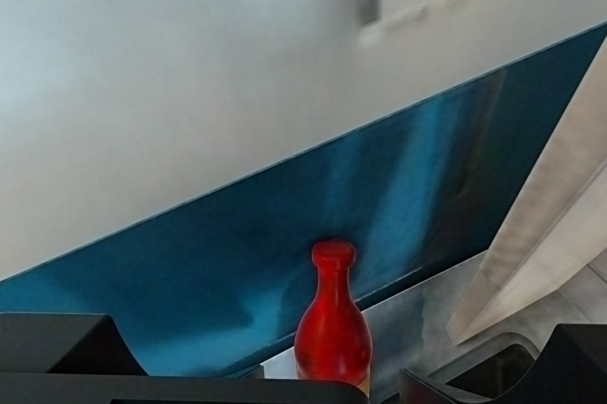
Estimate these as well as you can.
Comparing distances from the fingertips to the spot at (410, 356) and to the spot at (497, 362), the shorter one belongs to the spot at (410, 356).
Moving straight along its axis, the tool tip reaches the level of the spot at (231, 372) after 4.5 cm.
Lining my fingers up with the spot at (231, 372) takes a sideways move of 6.5 cm to the left.
